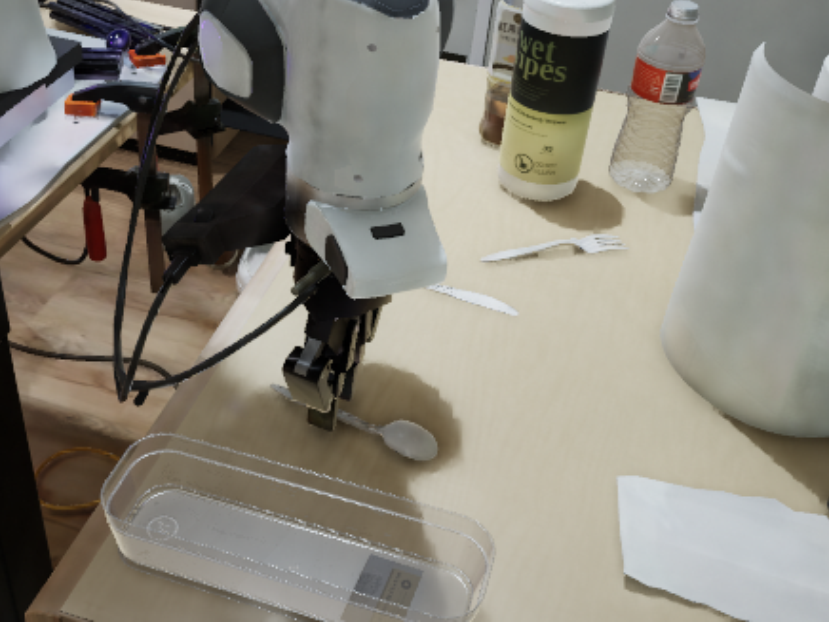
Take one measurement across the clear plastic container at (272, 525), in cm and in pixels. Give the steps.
True size ~ 26.0 cm
Edge pixels: (102, 488), (484, 597)
Size in the image = sqrt((484 - 102)**2 + (597 - 488)**2) = 397 px
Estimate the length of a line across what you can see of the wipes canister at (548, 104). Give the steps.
True size ~ 8.5 cm
Edge pixels: (507, 98), (592, 111)
Size in the image = sqrt((592 - 507)**2 + (111 - 98)**2) = 86 px
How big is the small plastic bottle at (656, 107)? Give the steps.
True size ~ 18.3 cm
Edge pixels: (635, 191), (679, 21)
Size in the image = sqrt((679 - 635)**2 + (191 - 21)**2) = 176 px
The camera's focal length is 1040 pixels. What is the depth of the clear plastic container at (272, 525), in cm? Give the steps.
Distance = focal length * true size / size in the image = 1040 * 26.0 / 397 = 68.1 cm
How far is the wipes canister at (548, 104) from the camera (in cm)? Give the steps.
Distance = focal length * true size / size in the image = 1040 * 8.5 / 86 = 102.8 cm
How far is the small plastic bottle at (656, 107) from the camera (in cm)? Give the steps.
Distance = focal length * true size / size in the image = 1040 * 18.3 / 176 = 108.1 cm
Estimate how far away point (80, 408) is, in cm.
185.7
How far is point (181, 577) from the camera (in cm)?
68.4
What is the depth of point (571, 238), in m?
1.01
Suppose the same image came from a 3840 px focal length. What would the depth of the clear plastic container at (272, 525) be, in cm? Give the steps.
Distance = focal length * true size / size in the image = 3840 * 26.0 / 397 = 251.5 cm
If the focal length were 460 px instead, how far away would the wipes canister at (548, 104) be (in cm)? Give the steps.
Distance = focal length * true size / size in the image = 460 * 8.5 / 86 = 45.5 cm
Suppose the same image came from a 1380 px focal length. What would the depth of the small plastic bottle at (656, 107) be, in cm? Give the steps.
Distance = focal length * true size / size in the image = 1380 * 18.3 / 176 = 143.5 cm
